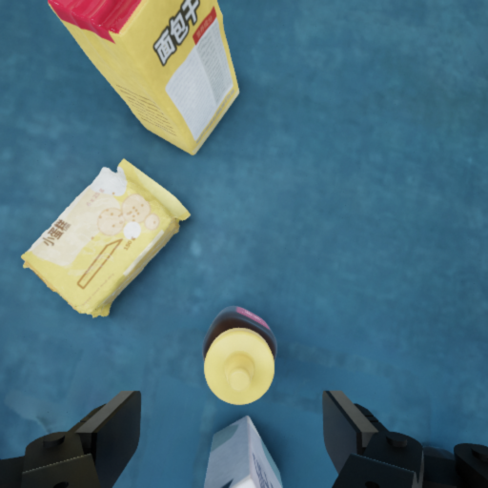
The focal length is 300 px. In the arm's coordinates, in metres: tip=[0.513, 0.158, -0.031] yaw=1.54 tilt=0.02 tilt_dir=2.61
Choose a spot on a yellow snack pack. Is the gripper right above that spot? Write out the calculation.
Yellow snack pack: at (83, 233)
Spot straight below the gripper: (233, 389)
Offset right in the image ≈ -0.144 m
Offset up in the image ≈ 0.100 m
Image right, in the arm's axes = (cos(yaw), sin(yaw)) = (cos(1.54), sin(1.54)) = (0.031, 1.000)
Image up, in the arm's axes = (-sin(yaw), cos(yaw)) = (-1.000, 0.031)
Move = offset right × image right + offset up × image up = -0.144 × (0.031, 1.000) + 0.100 × (-1.000, 0.031) = (-0.104, -0.141) m
New position = tip + move = (0.513, 0.158) + (-0.104, -0.141) = (0.409, 0.017) m
Length of the move = √((-0.104)² + (-0.141)²) = 0.175 m
Lined up (within 0.02 m)? 0.175 ≥ 0.02, so no
